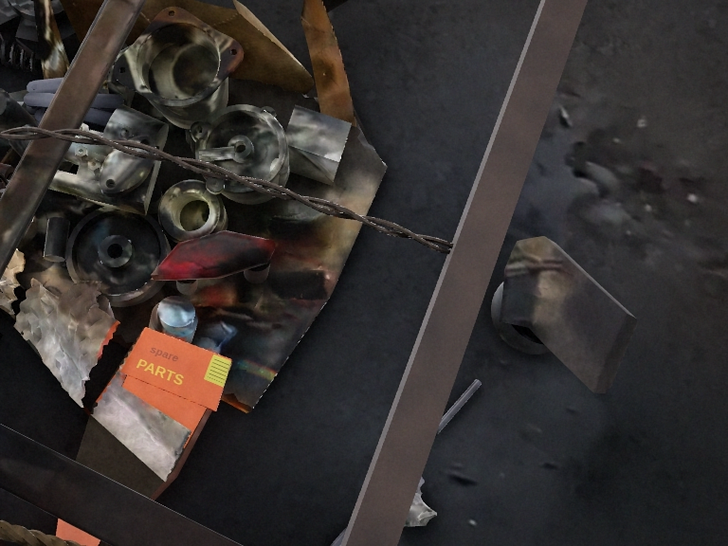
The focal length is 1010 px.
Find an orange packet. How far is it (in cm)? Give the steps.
Pixel: (141, 433)
Endpoints: (105, 386), (199, 433)
Apparent size = sqrt((199 - 105)^2 + (433 - 386)^2) = 105 px
Actual size: about 6.5 cm
Depth = focal length * actual size / apparent size = 1010 * 6.5 / 105 = 62.5 cm
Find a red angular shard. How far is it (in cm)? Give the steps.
Pixel: (212, 252)
Endpoints: (151, 273), (271, 240)
Apparent size = sqrt((271 - 151)^2 + (273 - 240)^2) = 124 px
Actual size: about 7.9 cm
Depth = focal length * actual size / apparent size = 1010 * 7.9 / 124 = 64.3 cm
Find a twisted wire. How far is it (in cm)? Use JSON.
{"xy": [350, 215], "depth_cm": 47.6}
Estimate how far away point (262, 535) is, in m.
0.65
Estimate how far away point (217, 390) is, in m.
0.62
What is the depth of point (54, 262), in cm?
67.0
